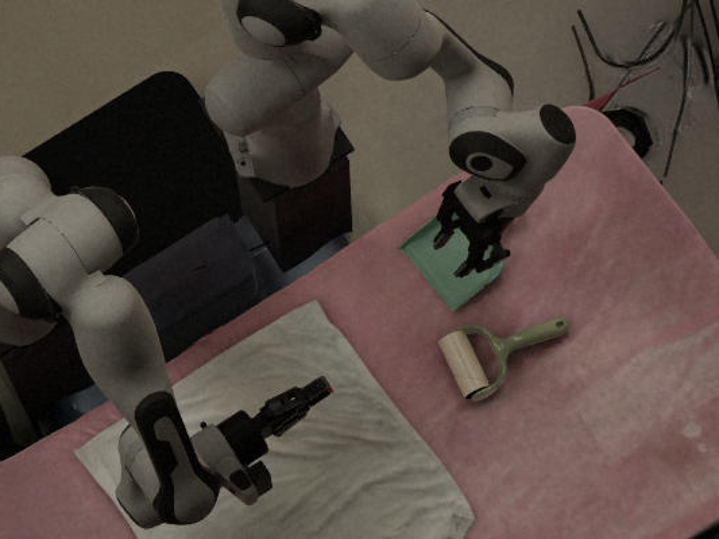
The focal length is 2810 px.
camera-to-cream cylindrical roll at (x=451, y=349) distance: 4.4 m.
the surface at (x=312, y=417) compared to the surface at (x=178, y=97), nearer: The surface at (x=312, y=417).
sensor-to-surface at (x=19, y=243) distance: 3.8 m.
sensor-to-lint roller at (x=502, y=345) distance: 4.4 m.
